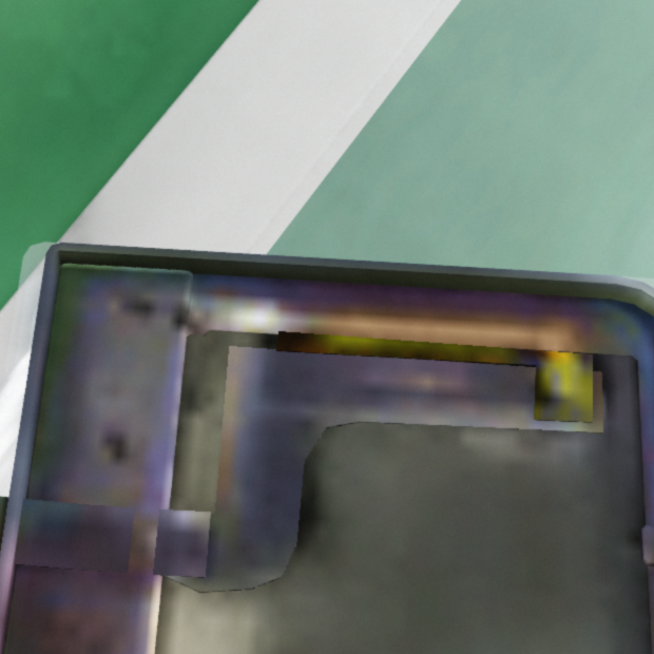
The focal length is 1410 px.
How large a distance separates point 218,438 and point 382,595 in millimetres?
31

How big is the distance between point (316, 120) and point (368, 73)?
2.2cm

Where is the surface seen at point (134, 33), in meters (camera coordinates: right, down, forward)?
(-0.057, -0.086, 0.423)

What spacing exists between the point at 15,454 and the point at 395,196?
22.3 centimetres

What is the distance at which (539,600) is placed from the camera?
0.591 feet

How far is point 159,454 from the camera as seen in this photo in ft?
0.615

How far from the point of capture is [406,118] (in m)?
0.406

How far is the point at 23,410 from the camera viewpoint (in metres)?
0.187

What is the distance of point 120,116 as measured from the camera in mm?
408

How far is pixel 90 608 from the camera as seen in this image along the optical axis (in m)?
0.176

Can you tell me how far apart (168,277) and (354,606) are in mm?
55

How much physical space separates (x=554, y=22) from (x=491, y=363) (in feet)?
0.822

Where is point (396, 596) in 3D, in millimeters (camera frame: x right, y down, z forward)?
(9, 35, 179)

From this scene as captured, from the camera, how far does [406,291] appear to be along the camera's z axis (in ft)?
0.665

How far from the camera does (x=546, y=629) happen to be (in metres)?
0.178

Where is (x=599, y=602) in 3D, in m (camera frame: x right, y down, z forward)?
(0.035, 0.035, 0.180)

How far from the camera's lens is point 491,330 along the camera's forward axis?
0.657 ft
